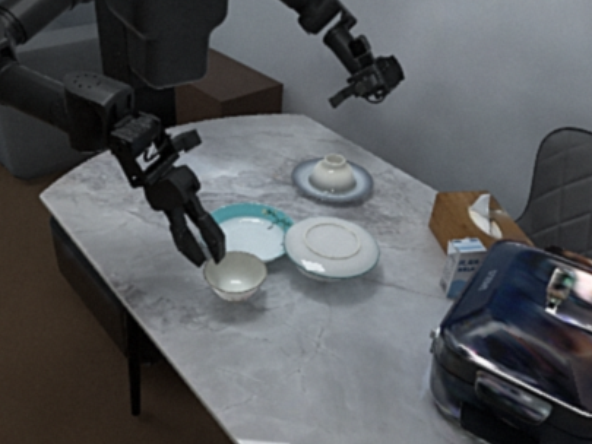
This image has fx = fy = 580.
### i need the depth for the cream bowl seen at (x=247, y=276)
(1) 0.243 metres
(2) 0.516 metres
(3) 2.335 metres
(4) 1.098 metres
4

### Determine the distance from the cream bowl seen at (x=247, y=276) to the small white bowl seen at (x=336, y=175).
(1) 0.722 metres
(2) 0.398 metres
2

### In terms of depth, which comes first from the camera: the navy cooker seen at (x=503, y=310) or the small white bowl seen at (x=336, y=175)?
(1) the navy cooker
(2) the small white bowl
1

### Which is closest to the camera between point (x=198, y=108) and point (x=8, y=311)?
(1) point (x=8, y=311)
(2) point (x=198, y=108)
1

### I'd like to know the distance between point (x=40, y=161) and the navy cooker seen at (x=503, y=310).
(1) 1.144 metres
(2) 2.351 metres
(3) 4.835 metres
2

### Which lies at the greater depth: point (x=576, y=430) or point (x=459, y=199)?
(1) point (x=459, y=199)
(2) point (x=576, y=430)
1

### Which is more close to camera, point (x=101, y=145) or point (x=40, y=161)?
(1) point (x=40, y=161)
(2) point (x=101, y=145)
2

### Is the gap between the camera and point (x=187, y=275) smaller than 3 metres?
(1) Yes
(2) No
1

